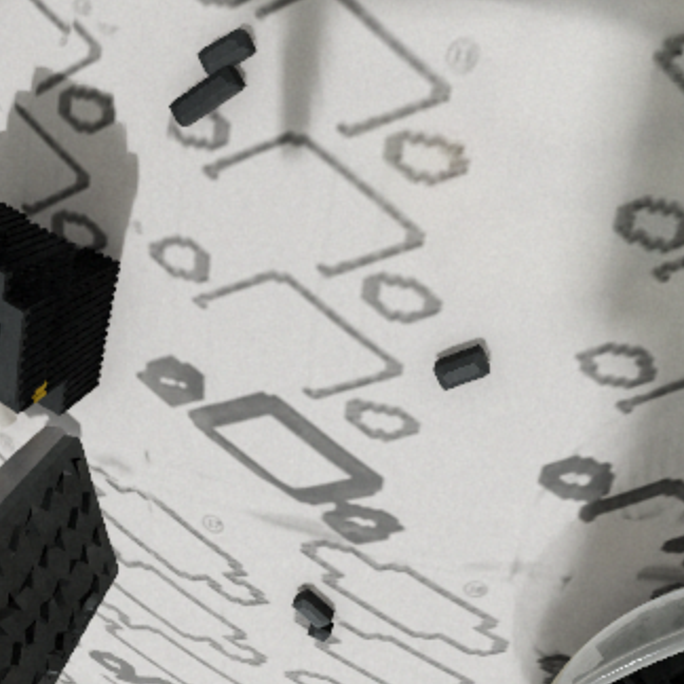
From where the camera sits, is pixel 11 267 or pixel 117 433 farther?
pixel 117 433

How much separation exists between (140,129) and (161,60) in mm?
21

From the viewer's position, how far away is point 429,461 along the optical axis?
0.613ft

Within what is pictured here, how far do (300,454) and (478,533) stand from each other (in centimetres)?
6.0

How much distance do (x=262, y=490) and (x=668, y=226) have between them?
14.5cm

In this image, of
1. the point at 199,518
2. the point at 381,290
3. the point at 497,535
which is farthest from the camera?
the point at 199,518

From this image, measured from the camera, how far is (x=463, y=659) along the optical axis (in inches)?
8.59

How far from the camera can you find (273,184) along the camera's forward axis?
166 mm

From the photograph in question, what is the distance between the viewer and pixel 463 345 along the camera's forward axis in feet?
0.560

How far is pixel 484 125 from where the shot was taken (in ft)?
0.485

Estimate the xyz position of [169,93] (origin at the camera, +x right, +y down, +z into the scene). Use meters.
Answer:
(-0.049, -0.066, 0.163)

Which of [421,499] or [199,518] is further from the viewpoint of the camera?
[199,518]

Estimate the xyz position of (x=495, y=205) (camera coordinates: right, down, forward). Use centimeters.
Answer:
(3.8, -3.4, 15.5)

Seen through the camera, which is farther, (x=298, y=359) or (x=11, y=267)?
(x=298, y=359)

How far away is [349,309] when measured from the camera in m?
0.174

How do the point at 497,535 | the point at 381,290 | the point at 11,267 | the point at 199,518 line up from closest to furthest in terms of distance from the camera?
the point at 11,267 → the point at 381,290 → the point at 497,535 → the point at 199,518

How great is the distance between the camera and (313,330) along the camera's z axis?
0.587 feet

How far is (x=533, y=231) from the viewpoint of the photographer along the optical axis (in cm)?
15.5

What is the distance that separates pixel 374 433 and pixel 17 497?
0.419 feet

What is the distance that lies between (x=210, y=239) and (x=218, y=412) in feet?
0.178

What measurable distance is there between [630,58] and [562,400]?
93mm

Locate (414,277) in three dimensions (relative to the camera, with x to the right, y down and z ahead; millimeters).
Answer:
(19, -17, 167)

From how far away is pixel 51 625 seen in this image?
73 mm
